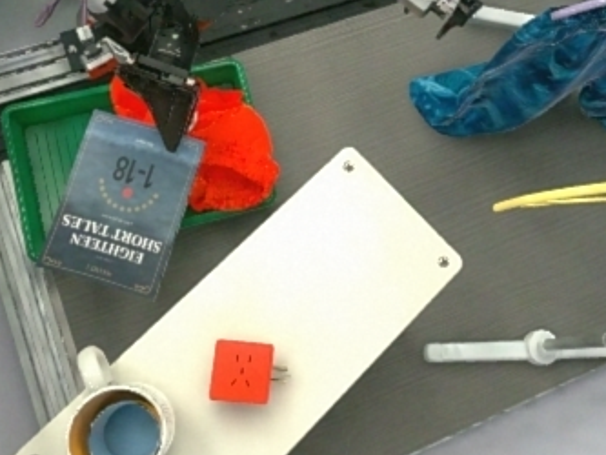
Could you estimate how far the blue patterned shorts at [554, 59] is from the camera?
about 104.9 centimeters

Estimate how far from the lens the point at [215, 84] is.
about 128.0 centimeters

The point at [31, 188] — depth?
about 121.9 centimeters

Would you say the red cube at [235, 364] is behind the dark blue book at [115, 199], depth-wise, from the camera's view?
no

